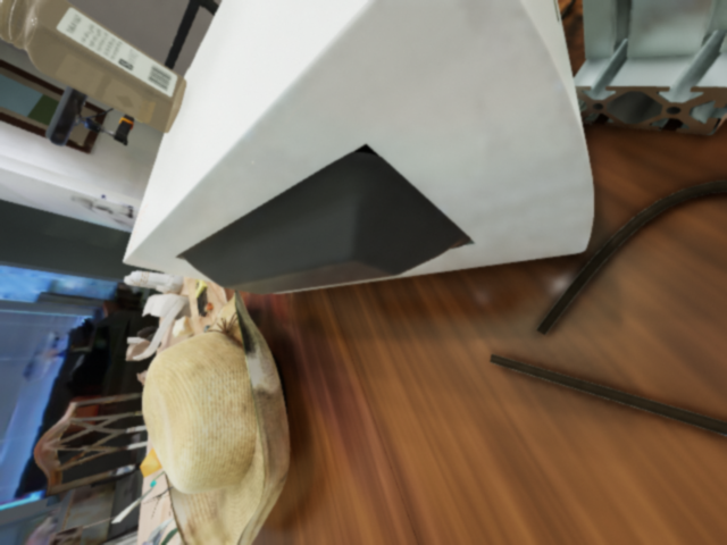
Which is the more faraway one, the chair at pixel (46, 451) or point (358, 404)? chair at pixel (46, 451)
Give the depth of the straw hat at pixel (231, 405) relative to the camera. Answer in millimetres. 296
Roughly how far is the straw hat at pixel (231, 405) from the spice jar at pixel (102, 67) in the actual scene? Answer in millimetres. 330
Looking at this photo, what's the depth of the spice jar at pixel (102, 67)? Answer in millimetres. 196
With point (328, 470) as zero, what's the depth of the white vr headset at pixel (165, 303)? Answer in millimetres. 354
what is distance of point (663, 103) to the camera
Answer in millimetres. 151
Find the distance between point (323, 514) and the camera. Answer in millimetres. 272
